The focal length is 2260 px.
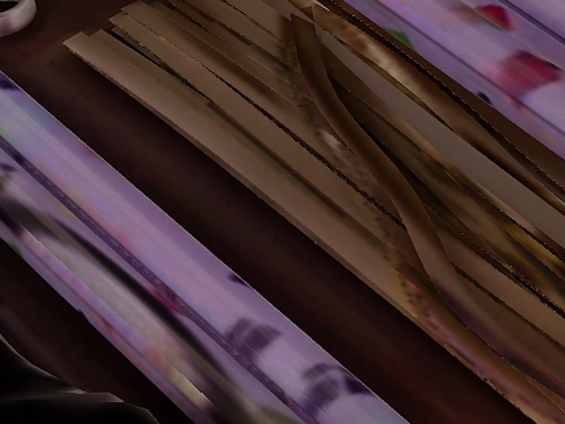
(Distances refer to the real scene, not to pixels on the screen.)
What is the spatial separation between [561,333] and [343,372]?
8.8 cm

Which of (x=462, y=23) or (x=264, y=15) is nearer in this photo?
(x=462, y=23)

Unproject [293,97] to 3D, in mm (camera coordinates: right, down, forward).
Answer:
(5, -51, 1007)

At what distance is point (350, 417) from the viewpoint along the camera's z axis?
829mm

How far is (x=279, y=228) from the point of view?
0.96 meters

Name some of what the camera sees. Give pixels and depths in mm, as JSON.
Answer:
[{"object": "purple roll", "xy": [511, 83], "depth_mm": 868}]

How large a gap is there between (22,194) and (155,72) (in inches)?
4.64

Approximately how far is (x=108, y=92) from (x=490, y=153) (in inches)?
7.66

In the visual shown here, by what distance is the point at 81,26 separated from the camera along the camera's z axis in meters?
1.09

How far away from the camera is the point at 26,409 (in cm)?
81.2

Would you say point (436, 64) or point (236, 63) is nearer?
point (436, 64)

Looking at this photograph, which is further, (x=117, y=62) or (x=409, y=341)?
(x=117, y=62)

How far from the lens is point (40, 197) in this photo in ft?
3.10

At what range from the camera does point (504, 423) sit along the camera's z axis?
0.85 meters

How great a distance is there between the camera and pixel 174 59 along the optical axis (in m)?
1.04

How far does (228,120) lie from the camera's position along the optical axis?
100.4 centimetres

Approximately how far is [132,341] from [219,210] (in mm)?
109

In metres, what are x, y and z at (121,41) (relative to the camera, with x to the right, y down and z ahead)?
(-0.076, -0.081, 1.073)
